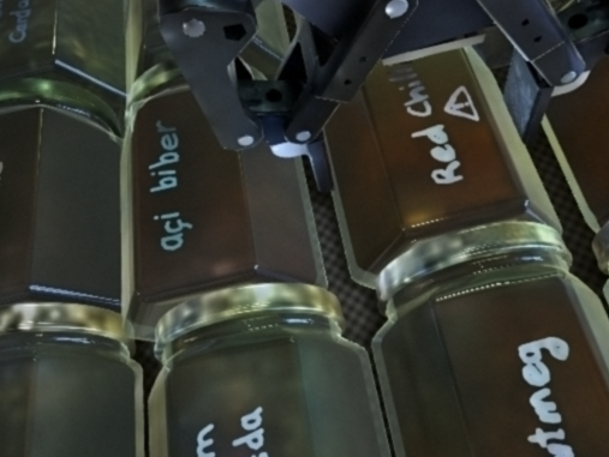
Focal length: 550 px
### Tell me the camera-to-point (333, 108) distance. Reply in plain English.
The camera sees point (333, 108) at a depth of 170 mm.

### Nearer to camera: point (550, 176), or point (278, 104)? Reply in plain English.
When point (550, 176) and point (278, 104) are compared by distance to the camera, the closer is point (278, 104).

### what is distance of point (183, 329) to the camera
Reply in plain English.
The distance between the lens and point (183, 329) is 171 mm.

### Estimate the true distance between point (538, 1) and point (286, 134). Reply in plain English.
The distance separating point (538, 1) and point (286, 134) is roughly 82 mm.

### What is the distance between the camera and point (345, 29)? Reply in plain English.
Relative to the camera, point (345, 29) sits at a depth of 147 mm.

